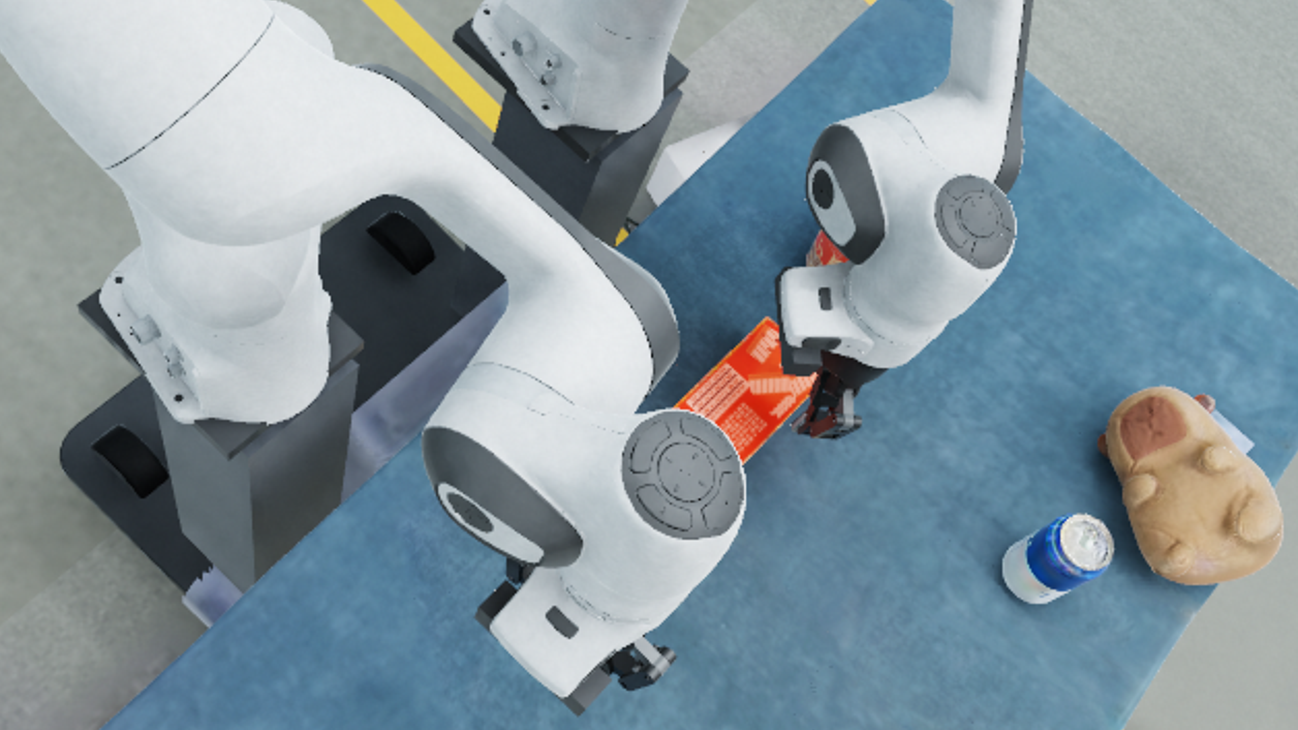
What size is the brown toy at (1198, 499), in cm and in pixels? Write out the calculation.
Real size ≈ 20.6 cm
Edges: (1152, 386), (1231, 580)
Size in pixels = √((1231 − 1152)² + (580 − 386)²) = 209 px
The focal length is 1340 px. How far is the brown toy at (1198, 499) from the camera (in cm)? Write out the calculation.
Depth = focal length × real size ÷ size in pixels = 1340 × 20.6 ÷ 209 = 132.1 cm
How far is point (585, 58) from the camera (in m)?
1.365
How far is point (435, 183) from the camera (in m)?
0.706
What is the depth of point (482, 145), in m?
0.716
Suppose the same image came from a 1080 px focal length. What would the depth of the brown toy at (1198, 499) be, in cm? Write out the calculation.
Depth = focal length × real size ÷ size in pixels = 1080 × 20.6 ÷ 209 = 106.4 cm
